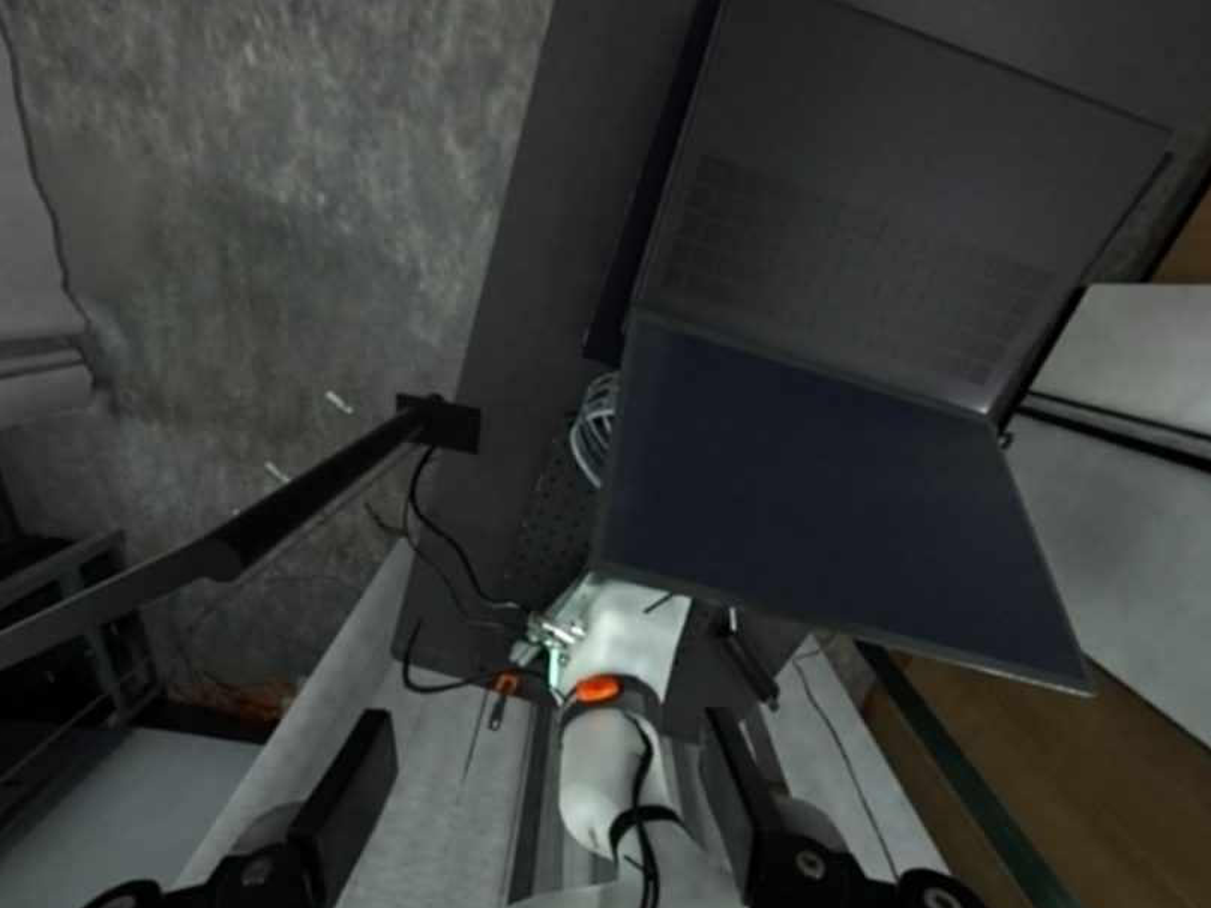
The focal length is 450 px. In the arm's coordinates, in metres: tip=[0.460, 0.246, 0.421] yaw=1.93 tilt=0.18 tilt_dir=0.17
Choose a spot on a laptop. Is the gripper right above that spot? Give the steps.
Laptop: pixel (781, 493)
Spot straight below the gripper: (582, 396)
Error right in the image ≈ 0.144 m
Error up in the image ≈ -0.010 m
Image right, in the arm's axes = (cos(yaw), sin(yaw)) = (cos(1.93), sin(1.93)) = (-0.352, 0.936)
Image up, in the arm's axes = (-sin(yaw), cos(yaw)) = (-0.936, -0.352)
Move = error right × image right + error up × image up = 0.144 × (-0.352, 0.936) + (-0.010) × (-0.936, -0.352) = (-0.041, 0.138) m
New position = tip + move = (0.460, 0.246) + (-0.041, 0.138) = (0.419, 0.384) m
Length of the move = √((-0.041)² + 0.138²) = 0.144 m
Lined up (within 0.02 m)? 0.144 ≥ 0.02, so no
